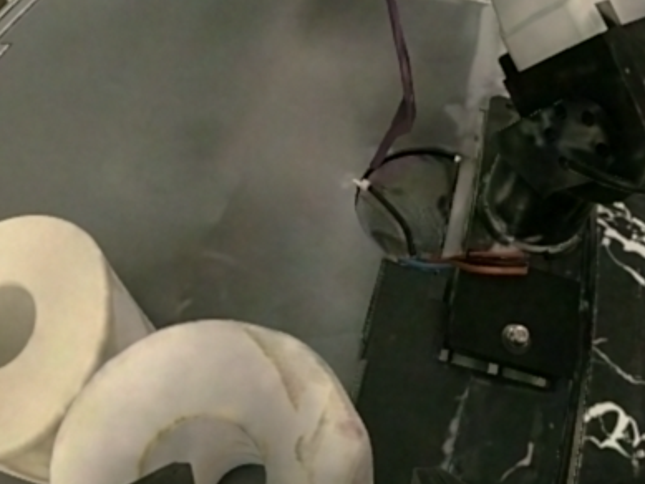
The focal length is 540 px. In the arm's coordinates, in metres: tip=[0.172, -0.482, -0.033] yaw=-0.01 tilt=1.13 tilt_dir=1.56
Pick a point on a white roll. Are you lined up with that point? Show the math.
White roll: pixel (53, 307)
Going straight down, the gripper lands at: (306, 472)
Gap right in the image ≈ -0.099 m
Gap up in the image ≈ 0.055 m
Image right, in the arm's axes = (cos(yaw), sin(yaw)) = (cos(-0.01), sin(-0.01)) = (1.000, -0.010)
Image up, in the arm's axes = (-sin(yaw), cos(yaw)) = (0.010, 1.000)
Move = gap right × image right + gap up × image up = -0.099 × (1.000, -0.010) + 0.055 × (0.010, 1.000) = (-0.098, 0.056) m
New position = tip + move = (0.172, -0.482) + (-0.098, 0.056) = (0.074, -0.426) m
Length of the move = √((-0.098)² + 0.056²) = 0.113 m
Lined up (within 0.02 m)? 0.113 ≥ 0.02, so no
